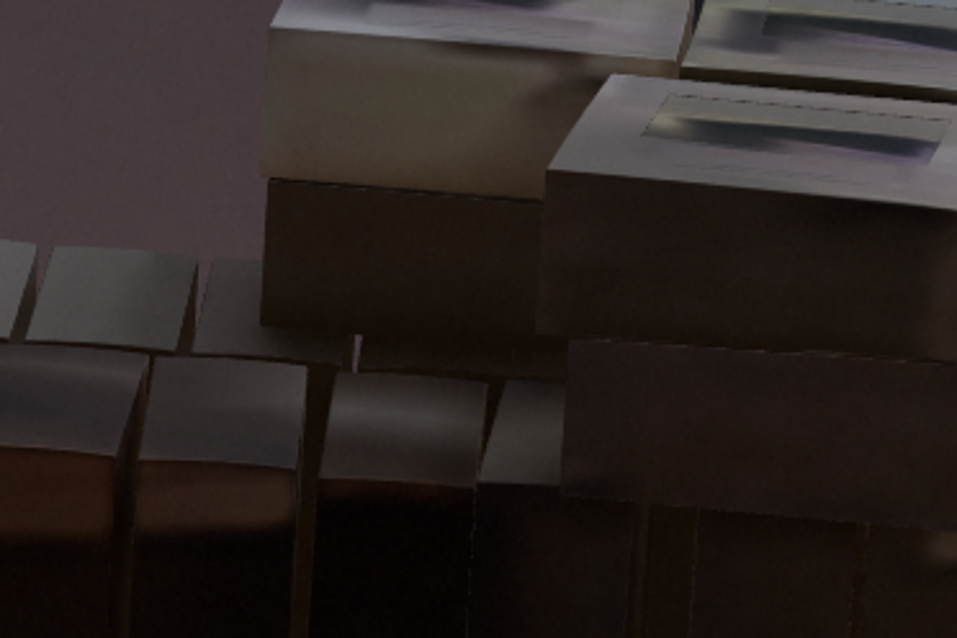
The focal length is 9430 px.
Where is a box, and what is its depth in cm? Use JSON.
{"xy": [428, 271], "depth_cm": 210.1}
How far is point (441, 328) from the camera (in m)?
2.106
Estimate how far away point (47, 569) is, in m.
2.001
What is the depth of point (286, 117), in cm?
209.6
